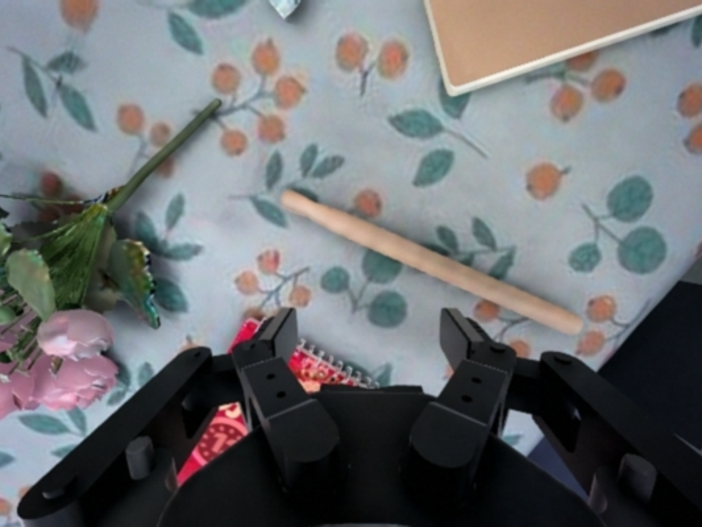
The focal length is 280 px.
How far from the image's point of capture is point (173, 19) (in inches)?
7.64

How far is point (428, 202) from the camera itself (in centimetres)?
21.0

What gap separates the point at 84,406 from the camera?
21.0 cm

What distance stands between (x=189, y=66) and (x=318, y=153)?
110 mm

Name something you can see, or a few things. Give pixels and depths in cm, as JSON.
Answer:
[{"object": "wooden stick", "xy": [451, 270], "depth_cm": 20.1}, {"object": "pink flower bouquet", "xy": [12, 368], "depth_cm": 17.5}]

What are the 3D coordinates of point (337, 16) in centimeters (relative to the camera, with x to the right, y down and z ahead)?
(-1.0, -16.9, 19.3)

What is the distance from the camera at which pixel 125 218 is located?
215 mm

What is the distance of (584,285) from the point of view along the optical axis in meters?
0.218

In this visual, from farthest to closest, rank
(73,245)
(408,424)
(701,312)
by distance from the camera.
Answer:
(701,312)
(73,245)
(408,424)

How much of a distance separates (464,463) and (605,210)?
0.239 metres

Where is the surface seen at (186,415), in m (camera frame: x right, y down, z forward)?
(-0.059, 0.054, 0.099)

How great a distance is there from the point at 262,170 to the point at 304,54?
3.33 inches

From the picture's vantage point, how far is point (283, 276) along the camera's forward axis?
220mm

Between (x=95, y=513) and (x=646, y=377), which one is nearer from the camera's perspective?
(x=95, y=513)

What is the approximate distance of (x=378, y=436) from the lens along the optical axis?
68 mm

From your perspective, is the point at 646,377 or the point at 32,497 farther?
the point at 646,377

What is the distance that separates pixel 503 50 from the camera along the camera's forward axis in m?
0.185

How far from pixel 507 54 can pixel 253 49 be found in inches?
6.71
